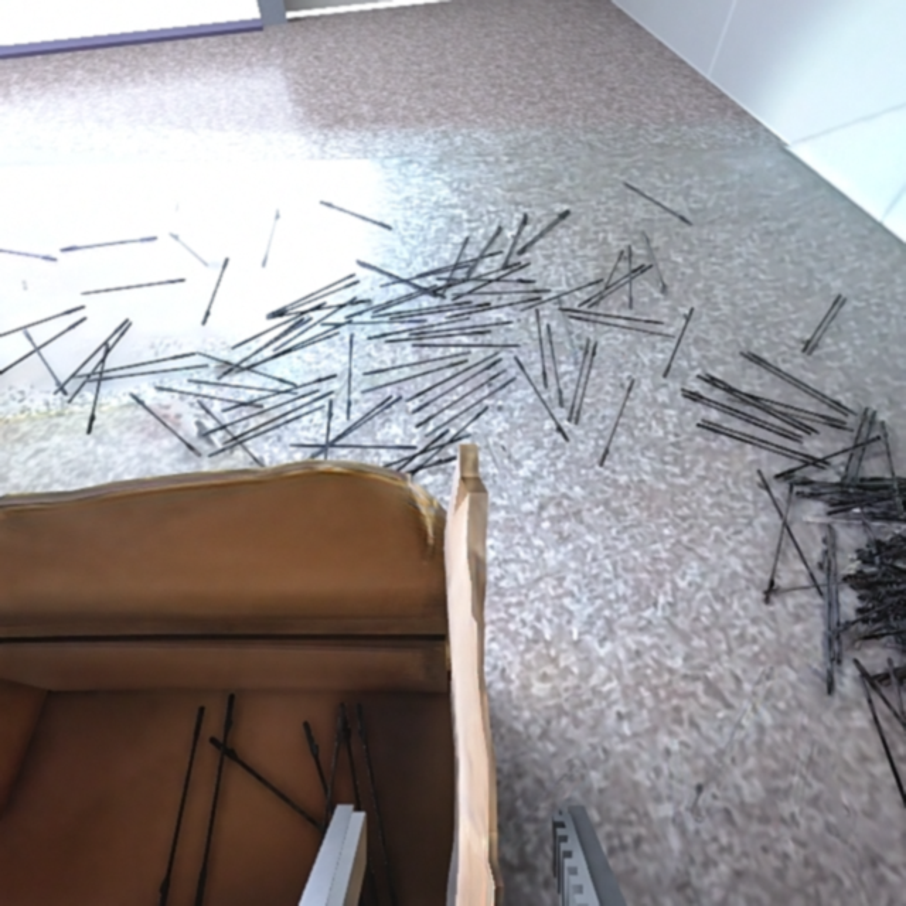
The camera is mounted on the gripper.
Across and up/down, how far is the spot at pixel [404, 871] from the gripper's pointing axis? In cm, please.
left by 3.2 centimetres, down by 17.4 centimetres

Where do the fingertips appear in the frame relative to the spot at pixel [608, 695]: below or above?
below

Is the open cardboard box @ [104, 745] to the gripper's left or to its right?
left

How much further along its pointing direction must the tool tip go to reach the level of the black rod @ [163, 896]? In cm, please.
around 19.6 centimetres

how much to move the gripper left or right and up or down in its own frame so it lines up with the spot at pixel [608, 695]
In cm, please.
right by 11.1 centimetres, down by 9.5 centimetres

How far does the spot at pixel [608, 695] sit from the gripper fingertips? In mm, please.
around 303 millimetres

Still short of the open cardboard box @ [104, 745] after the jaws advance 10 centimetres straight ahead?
yes

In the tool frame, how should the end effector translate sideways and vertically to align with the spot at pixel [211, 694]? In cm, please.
left by 17.4 centimetres, down by 9.1 centimetres

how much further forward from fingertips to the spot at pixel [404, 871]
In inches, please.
around 8.1 inches

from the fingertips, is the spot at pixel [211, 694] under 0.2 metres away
no

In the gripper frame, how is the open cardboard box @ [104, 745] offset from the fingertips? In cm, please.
left by 23.9 centimetres, down by 11.8 centimetres, forward by 24.2 centimetres

